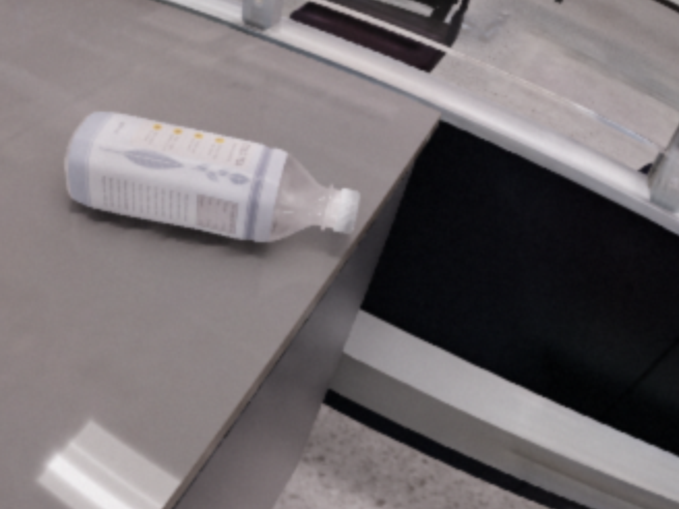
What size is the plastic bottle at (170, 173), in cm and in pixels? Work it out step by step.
Real size ≈ 18.9 cm
Edges: (66, 152), (339, 209)
Size in the image = √((339 - 66)² + (209 - 152)²) = 279 px
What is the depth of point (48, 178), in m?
0.39
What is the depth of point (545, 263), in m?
0.66
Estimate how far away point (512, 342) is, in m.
0.75
